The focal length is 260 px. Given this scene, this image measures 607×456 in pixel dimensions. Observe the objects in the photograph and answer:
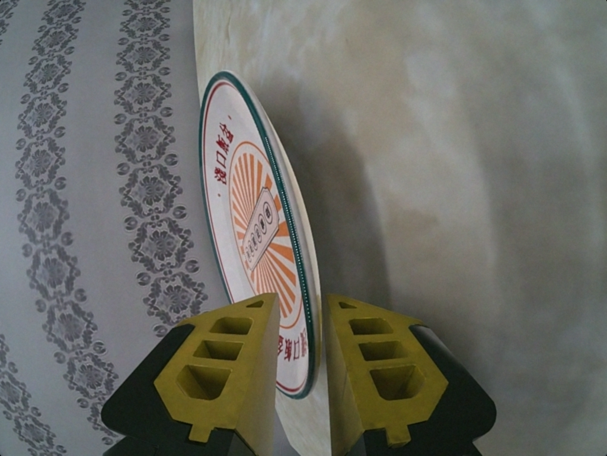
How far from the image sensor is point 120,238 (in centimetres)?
22.4

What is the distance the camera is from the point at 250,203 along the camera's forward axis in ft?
0.541

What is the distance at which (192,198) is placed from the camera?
0.268 meters

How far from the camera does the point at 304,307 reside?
2.86 inches

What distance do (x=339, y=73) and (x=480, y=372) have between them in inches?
5.00

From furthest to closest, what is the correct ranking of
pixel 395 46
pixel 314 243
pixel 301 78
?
pixel 314 243, pixel 301 78, pixel 395 46

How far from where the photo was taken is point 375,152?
91 mm

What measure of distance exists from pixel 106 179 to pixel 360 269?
265mm

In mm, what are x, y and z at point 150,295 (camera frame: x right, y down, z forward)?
(-161, 72, 236)

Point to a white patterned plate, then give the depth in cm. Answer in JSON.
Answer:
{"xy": [251, 174], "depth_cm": 15.1}

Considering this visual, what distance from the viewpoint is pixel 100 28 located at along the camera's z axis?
19.5 centimetres

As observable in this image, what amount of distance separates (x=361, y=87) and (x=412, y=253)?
0.064m

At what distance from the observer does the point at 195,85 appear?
27.0cm

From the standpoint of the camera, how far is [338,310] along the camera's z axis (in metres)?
0.075

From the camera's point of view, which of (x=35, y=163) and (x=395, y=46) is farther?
(x=35, y=163)

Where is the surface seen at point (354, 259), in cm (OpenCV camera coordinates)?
(2.2, 1.4, 11.3)

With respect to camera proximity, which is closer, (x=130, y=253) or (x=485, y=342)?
(x=485, y=342)

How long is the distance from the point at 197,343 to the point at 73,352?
0.274m
